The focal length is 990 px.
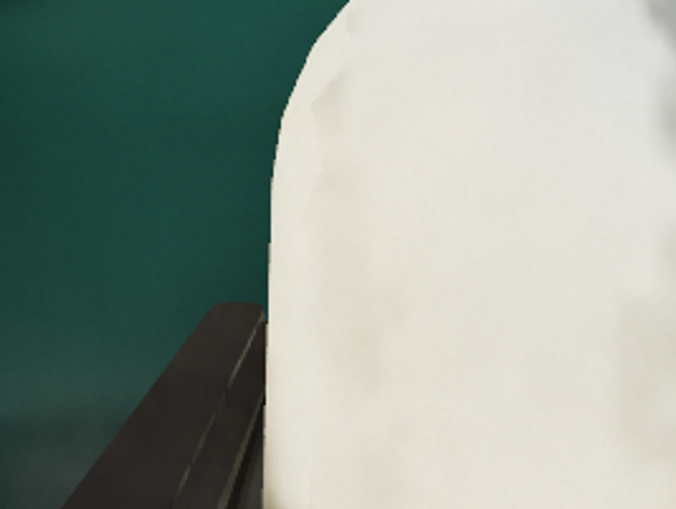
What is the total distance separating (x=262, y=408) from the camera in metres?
0.061

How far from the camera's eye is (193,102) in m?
0.110

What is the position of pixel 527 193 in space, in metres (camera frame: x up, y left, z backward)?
(0.003, -0.009, -0.047)

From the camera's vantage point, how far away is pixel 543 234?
4.6 cm

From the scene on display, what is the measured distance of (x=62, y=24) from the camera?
0.370ft

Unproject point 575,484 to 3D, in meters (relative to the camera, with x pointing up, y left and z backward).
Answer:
(-0.010, -0.011, -0.043)

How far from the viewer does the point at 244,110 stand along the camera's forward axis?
0.109m

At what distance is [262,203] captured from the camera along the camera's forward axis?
108 millimetres

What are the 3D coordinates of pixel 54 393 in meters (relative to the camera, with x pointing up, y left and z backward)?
(-0.015, 0.030, -0.109)

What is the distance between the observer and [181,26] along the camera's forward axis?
11.1 cm

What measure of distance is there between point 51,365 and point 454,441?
7.4 centimetres

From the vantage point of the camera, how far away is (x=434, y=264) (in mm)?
46

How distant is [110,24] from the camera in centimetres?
11.2
